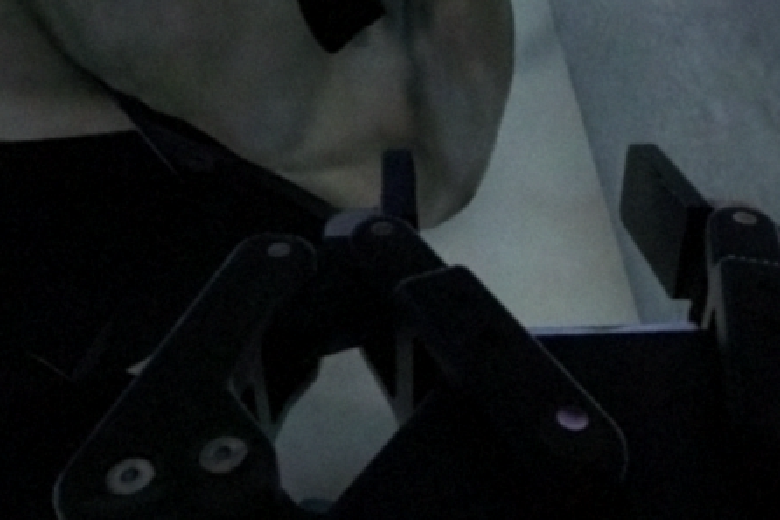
Distance from the end of the fingers to point (508, 0), please. Reply in plain English.
I estimate 5.5 centimetres.
